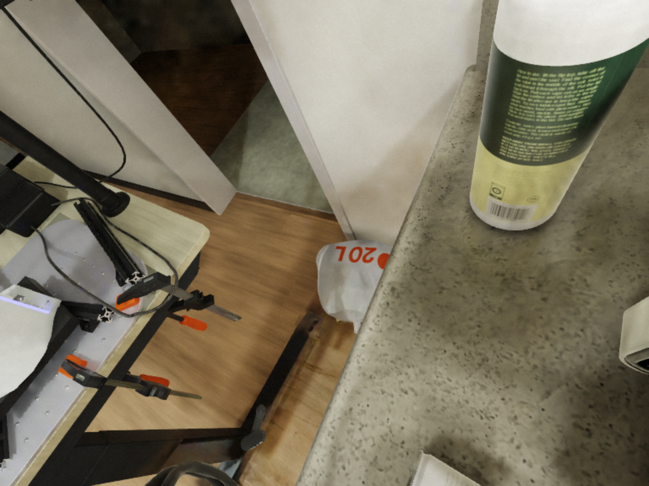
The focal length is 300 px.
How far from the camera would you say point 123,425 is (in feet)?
4.223

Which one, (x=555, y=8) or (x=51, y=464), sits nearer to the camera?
(x=555, y=8)

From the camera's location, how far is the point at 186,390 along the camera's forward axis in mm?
1282

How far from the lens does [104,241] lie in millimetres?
595

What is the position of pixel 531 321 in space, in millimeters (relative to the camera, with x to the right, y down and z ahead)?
(188, 72, 277)

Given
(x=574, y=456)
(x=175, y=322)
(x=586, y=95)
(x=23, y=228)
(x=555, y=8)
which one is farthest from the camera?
(x=175, y=322)

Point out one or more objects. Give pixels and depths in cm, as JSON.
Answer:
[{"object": "white capped container", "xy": [515, 130], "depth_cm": 22.3}]

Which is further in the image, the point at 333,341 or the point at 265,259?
the point at 265,259

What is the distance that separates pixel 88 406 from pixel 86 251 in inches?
11.80

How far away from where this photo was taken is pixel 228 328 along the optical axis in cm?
136.9

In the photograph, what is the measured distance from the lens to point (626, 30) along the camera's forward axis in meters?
0.157

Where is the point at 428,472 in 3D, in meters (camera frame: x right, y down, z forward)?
(0.072, 0.159, 0.210)

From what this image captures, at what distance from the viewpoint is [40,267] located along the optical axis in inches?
25.57

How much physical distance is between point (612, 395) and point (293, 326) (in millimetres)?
1125

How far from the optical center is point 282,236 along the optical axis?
1.542 meters

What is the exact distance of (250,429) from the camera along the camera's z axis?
3.501 ft

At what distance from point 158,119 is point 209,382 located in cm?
115.3

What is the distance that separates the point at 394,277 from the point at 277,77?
0.543 m
